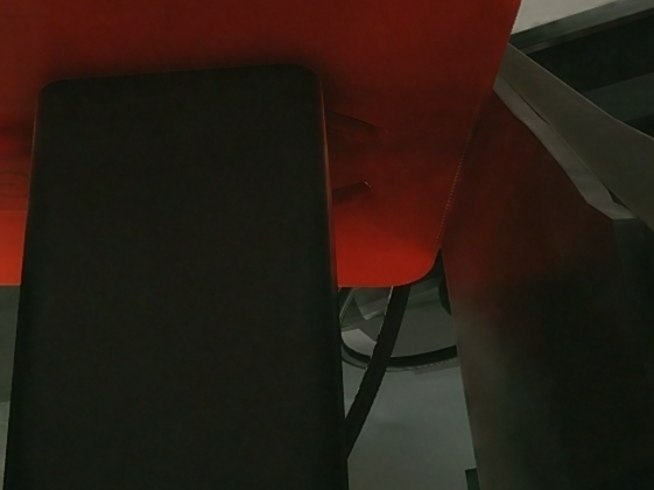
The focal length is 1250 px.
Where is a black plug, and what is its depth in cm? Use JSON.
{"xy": [122, 476], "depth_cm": 9.2}
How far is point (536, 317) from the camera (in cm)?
10.6
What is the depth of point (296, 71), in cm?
10.9
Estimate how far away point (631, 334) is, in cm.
8.4
